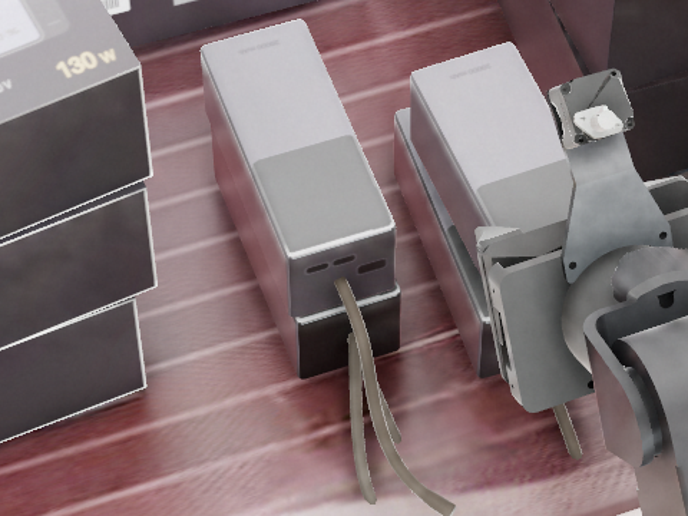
Can you tell how far the surface at [138, 260] is from the camera? Use a full sentence.
Answer:
The camera sees the surface at [138, 260] at a depth of 116.6 cm.
Does the grey power bank at [260, 131] sit beyond the 63 cm mark from the camera? Reply YES or NO.
Answer:
YES
For this photo, is the surface at [617, 121] or the surface at [634, 19] closer to the camera? Use a full sentence.
Answer:
Comparing how far the surface at [617, 121] and the surface at [634, 19] are from the camera, the nearer is the surface at [617, 121].
